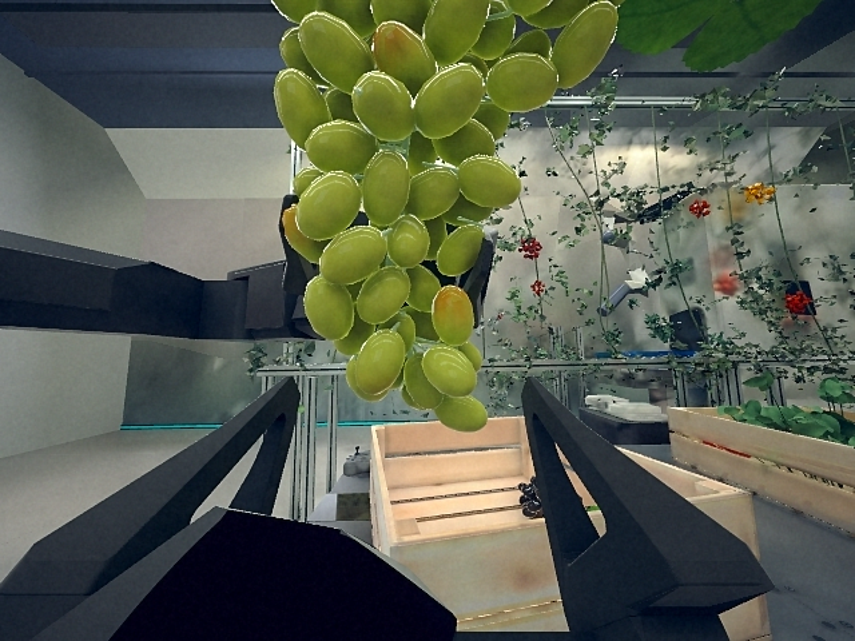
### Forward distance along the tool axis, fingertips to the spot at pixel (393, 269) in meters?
about 0.027 m

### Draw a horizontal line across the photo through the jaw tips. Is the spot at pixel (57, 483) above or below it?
below

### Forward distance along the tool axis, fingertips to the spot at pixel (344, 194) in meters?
about 0.025 m

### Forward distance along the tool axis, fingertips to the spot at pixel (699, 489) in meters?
about 0.058 m

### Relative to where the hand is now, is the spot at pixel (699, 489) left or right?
right

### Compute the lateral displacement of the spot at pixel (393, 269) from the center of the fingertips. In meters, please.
left by 0.007 m

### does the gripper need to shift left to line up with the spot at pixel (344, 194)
yes

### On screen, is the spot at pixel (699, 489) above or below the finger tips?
below

